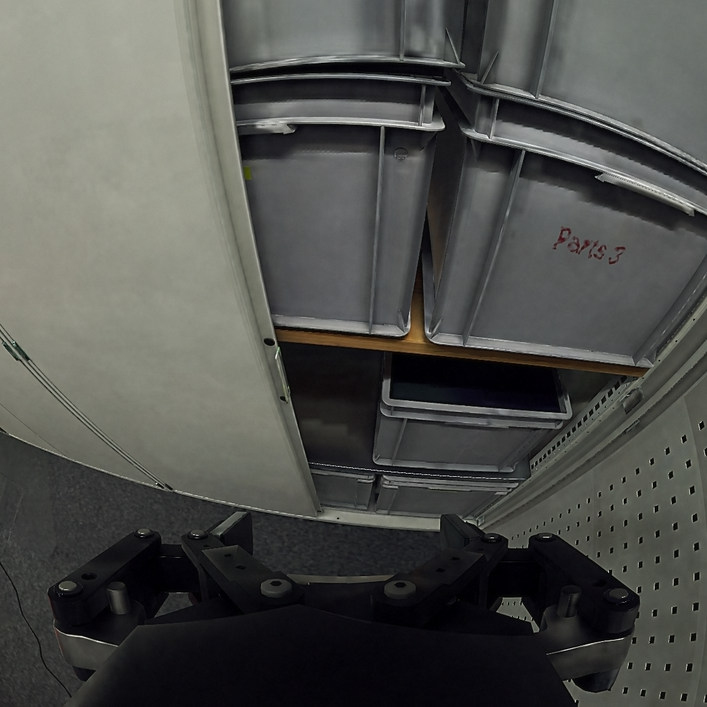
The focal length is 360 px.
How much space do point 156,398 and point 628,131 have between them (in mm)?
807

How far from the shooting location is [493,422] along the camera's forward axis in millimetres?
667

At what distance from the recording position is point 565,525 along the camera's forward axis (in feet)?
1.95

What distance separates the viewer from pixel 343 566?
1.19 meters

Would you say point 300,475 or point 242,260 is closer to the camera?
point 242,260

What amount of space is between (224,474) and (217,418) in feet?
1.31

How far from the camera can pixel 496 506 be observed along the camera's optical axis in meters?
1.08

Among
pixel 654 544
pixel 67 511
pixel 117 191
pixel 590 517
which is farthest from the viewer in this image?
pixel 67 511

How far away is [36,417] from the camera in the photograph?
36.76 inches

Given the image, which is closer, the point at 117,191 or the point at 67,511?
the point at 117,191

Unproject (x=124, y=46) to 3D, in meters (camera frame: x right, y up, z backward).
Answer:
(-0.182, 0.248, -0.170)

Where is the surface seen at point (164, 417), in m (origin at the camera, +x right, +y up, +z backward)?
(-0.412, -0.135, -0.698)

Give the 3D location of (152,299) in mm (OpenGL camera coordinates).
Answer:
(-258, 71, -409)

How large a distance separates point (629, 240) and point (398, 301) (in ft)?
0.95

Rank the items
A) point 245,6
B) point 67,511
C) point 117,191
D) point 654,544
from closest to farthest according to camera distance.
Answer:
1. point 245,6
2. point 117,191
3. point 654,544
4. point 67,511

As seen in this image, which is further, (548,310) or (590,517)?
(590,517)

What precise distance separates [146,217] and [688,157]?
1.802 feet

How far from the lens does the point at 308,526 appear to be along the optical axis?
1293mm

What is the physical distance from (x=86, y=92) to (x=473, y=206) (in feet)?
1.25

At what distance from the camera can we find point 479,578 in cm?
8.0

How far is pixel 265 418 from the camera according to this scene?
2.065 ft

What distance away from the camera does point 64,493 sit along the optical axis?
4.179 ft

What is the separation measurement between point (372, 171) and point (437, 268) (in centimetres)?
22.4
